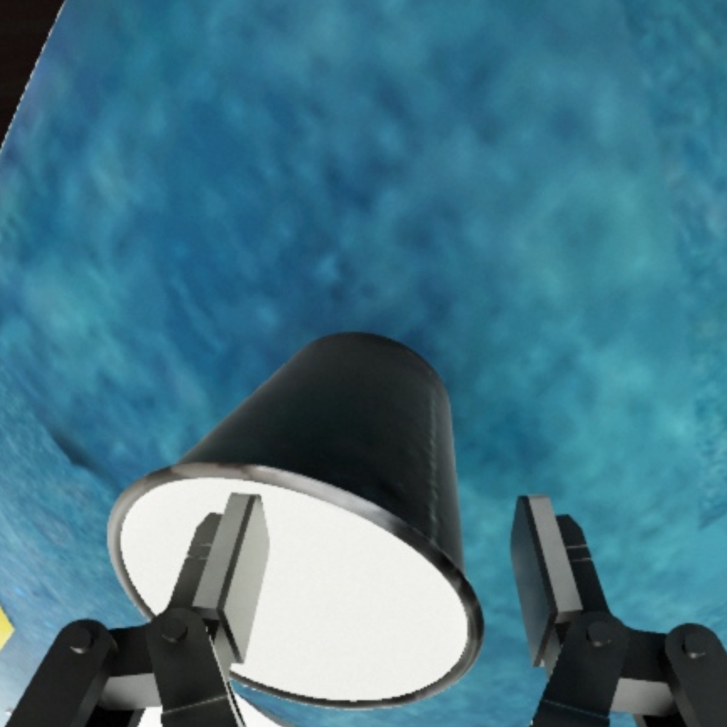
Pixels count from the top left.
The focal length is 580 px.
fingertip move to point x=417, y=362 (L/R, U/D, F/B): right by 1 cm, up by 1 cm, forward by 6 cm
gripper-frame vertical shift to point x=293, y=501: down by 4 cm
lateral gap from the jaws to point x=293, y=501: left by 3 cm
